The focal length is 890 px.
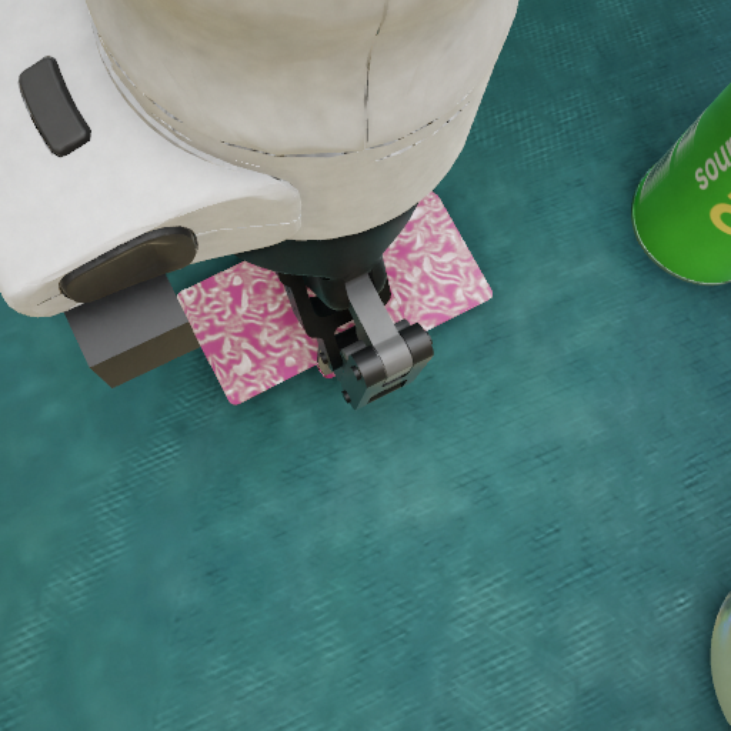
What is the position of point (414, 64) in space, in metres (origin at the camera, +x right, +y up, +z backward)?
(0.009, 0.052, -0.154)

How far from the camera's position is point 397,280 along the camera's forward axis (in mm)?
403

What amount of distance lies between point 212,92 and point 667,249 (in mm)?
296

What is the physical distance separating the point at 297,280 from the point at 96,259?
0.379 feet

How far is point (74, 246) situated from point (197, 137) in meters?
0.035

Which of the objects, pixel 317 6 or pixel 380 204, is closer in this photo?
pixel 317 6

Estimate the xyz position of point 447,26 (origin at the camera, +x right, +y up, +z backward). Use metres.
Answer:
(0.014, 0.057, -0.149)

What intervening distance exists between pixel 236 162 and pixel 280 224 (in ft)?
0.074

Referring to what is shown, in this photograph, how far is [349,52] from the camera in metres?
0.142

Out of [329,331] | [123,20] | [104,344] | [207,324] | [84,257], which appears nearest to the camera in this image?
[123,20]

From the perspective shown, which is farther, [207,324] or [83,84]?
[207,324]

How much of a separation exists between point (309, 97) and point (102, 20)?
0.142 feet

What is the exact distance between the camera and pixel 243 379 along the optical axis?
38.6cm

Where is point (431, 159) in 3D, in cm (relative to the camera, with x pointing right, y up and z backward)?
(1.5, 4.5, -19.3)

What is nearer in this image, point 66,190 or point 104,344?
point 66,190

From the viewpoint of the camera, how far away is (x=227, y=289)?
15.50 inches

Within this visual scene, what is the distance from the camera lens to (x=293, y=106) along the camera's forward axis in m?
0.156

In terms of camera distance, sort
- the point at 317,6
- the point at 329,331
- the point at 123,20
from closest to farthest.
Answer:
the point at 317,6
the point at 123,20
the point at 329,331

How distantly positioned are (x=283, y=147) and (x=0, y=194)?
0.064 m

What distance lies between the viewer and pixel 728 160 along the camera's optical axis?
0.333 m

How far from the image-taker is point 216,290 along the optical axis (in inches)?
15.48

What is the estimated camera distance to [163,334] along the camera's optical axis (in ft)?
0.684

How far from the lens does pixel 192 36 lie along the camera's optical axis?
14.4 cm
